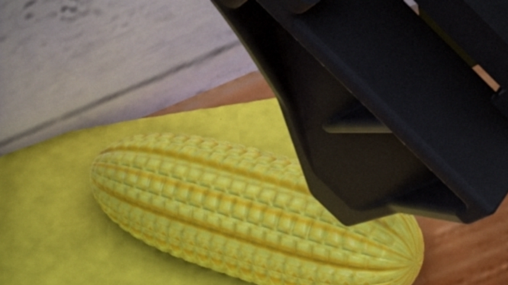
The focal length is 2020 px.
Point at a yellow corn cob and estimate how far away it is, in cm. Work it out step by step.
Location: (296, 243)
Opposite edges: (235, 277), (276, 154)
Span in the image = √((276 - 235)² + (277 - 154)²) = 130 px
Real span ≈ 3.3 cm
Distance from the camera = focal length × real span / span in the image = 2020 × 3.3 / 130 = 51.3 cm
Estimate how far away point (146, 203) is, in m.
0.520
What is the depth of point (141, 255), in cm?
53.7
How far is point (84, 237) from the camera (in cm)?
54.4
